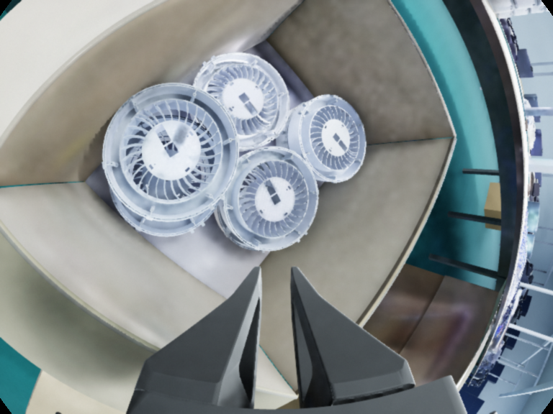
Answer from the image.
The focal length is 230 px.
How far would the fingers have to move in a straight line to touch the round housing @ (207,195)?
7.0 inches
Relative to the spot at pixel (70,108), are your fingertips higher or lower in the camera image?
lower
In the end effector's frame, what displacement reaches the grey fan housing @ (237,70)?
left 2.4 inches, then up 5.3 inches, then forward 11.6 inches
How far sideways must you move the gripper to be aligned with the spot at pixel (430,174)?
right 9.1 inches
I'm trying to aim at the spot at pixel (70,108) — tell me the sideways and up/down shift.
left 6.2 inches, then up 3.8 inches
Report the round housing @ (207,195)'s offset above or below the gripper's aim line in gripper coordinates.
down 0.9 inches
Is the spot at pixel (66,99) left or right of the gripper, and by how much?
left 5.8 inches
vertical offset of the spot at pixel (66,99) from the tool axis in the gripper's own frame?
up 4.1 inches
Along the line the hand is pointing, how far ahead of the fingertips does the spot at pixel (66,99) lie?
1.6 inches
